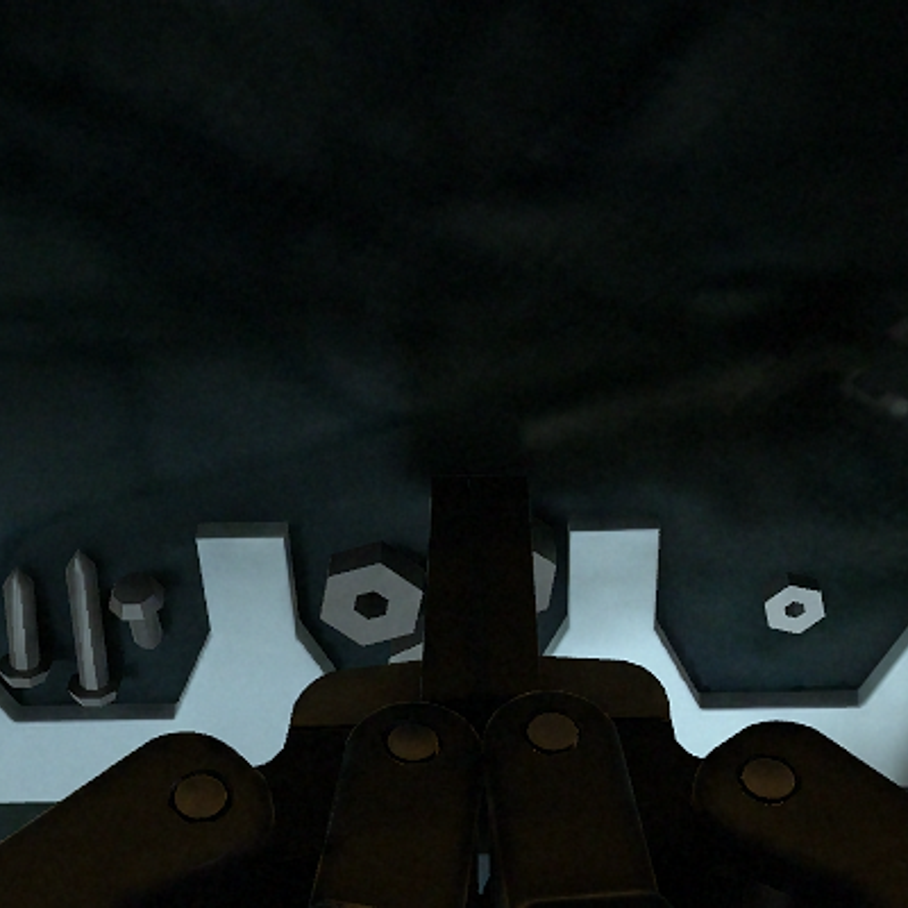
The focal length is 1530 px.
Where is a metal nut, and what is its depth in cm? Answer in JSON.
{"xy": [375, 561], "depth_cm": 20.5}
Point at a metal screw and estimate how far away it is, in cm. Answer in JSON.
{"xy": [87, 684], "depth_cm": 21.6}
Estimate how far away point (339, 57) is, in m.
0.17
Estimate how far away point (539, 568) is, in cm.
20.1
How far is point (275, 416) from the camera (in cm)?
19.7
